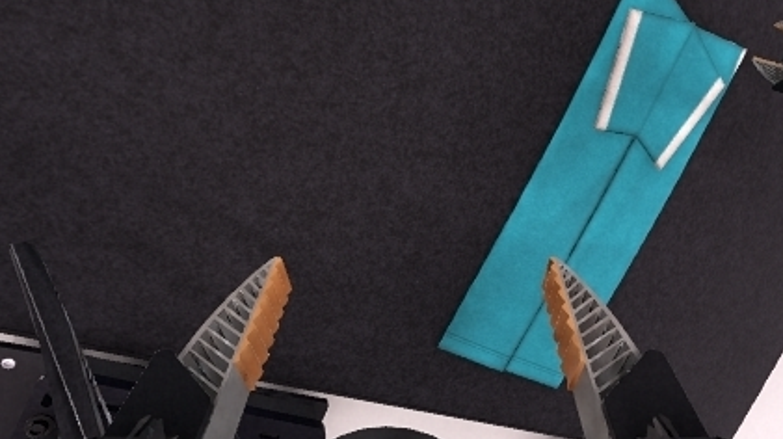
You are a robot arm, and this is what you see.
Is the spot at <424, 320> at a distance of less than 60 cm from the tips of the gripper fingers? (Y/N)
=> Y
